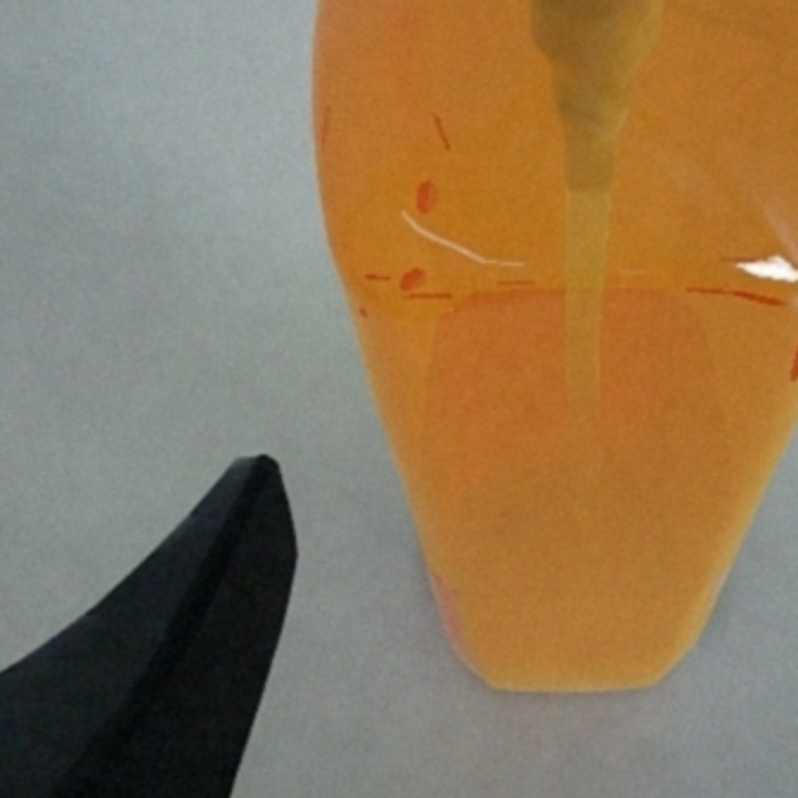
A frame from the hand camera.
how far to pixel (136, 48) from the fingertips
Reply in plain English.
The distance separating pixel (136, 48) from the fingertips is 419 mm.

Could you work out how far sideways the hand needs to shift to line up with pixel (275, 756)? Reply in plain English.
To line the gripper up with pixel (275, 756), it needs to move 87 mm to the left.

Compute the distance along the gripper's forward axis from the finger tips to pixel (275, 756). Reply in plain English.
In the pointing direction, the distance still to close between the jaws and pixel (275, 756) is 54 mm.

What's the lateral misalignment of pixel (365, 389) relative to the jaws? Reply in plain English.
The horizontal offset in the image from the tool tip to pixel (365, 389) is 72 mm to the left.

how much further does the gripper need to advance to be level with pixel (365, 389)
Reply in plain English.
The along-axis distance from the fingertips to pixel (365, 389) works out to 174 mm.

